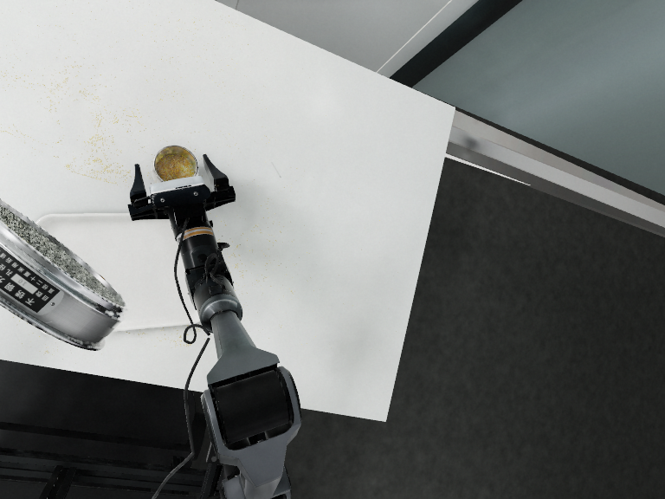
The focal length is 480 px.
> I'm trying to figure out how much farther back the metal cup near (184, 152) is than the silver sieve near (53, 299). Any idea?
15.2 inches
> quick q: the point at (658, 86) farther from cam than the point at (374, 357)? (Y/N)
Y
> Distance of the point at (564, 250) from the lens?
82.9 inches
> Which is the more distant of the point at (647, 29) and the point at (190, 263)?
the point at (647, 29)
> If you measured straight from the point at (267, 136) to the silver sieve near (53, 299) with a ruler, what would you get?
22.3 inches
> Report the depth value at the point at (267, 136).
35.9 inches
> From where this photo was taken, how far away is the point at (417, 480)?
71.2 inches
